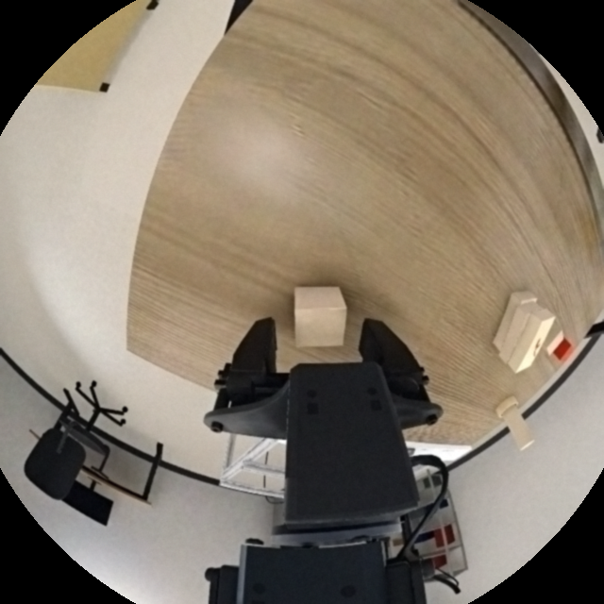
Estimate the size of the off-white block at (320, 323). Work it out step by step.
True size ≈ 3.9 cm
Edges: (320, 286), (320, 346)
Apparent size = 346 - 286 = 60 px
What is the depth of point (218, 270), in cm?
15.4
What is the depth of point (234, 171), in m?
0.12
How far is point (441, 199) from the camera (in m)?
0.13
